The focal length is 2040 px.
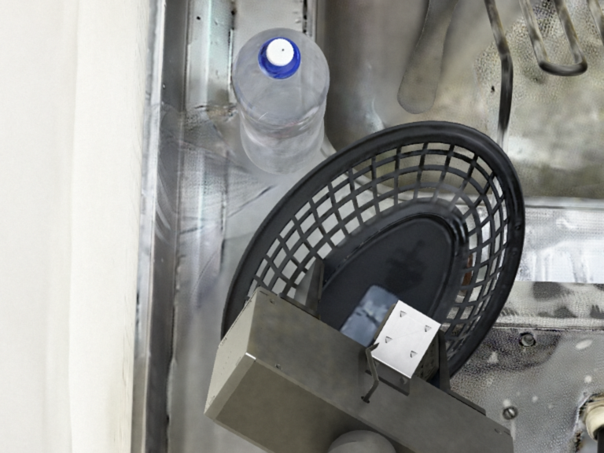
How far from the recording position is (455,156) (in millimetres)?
1199

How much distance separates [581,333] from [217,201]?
283 millimetres

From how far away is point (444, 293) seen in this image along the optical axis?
121.0 cm

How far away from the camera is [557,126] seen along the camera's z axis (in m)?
1.570

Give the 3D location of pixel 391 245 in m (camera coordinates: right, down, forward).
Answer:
(0.053, 0.011, 1.199)

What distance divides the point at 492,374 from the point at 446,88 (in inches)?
13.46

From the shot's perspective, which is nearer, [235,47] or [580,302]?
[580,302]

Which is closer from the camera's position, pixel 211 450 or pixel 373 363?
pixel 373 363

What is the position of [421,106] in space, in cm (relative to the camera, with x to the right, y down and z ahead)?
(9.2, -9.3, 157.1)

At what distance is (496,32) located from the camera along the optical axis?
1.412m

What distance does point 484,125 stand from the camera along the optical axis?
1.569m

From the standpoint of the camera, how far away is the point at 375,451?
101.4 cm

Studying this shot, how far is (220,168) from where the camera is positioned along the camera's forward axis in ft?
4.671

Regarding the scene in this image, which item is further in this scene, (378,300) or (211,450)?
(211,450)

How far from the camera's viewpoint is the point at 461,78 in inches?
62.10

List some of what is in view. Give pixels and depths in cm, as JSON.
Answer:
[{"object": "black oval basket", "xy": [412, 243], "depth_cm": 119.8}, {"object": "grey utensil", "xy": [425, 55], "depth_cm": 157.4}]

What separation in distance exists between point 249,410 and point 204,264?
0.373 meters

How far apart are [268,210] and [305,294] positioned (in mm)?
265
